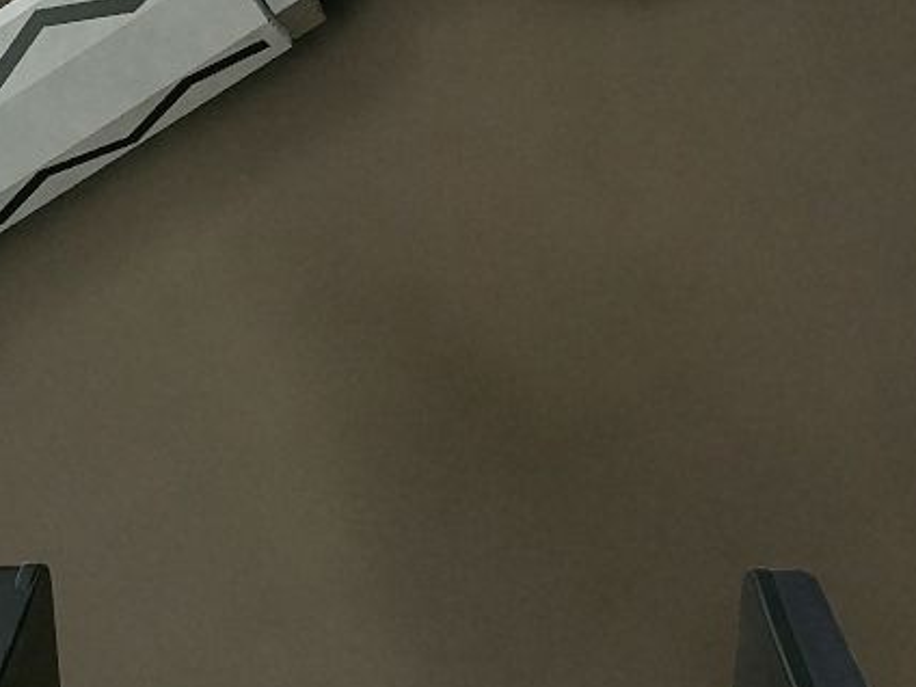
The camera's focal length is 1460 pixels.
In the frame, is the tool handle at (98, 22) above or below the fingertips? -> above
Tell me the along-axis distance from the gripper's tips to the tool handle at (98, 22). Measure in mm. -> 82 millimeters
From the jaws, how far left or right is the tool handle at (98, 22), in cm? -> 4.2 centimeters left
